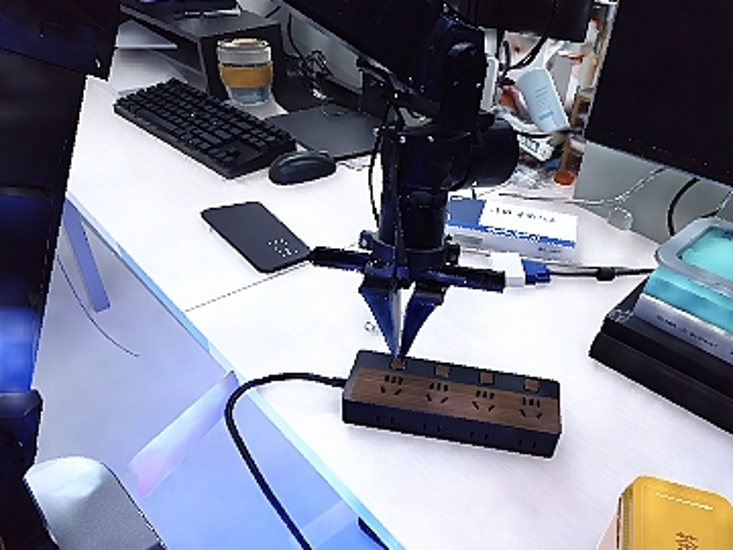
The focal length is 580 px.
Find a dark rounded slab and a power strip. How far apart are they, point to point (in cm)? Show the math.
Dark rounded slab: pixel (265, 255), depth: about 71.3 cm
Power strip: pixel (479, 410), depth: about 50.7 cm
Difference in the image plane: about 29.0 cm
Depth difference = 71.3 - 50.7 = 20.6 cm
Distance = sqrt(difference in the image plane^2 + depth difference^2) = sqrt(29.0^2 + 20.6^2) = 35.6 cm
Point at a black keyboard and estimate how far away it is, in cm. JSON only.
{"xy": [174, 102], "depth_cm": 101.9}
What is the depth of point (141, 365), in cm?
162.1
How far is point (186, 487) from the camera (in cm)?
133.1
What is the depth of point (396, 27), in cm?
37.3
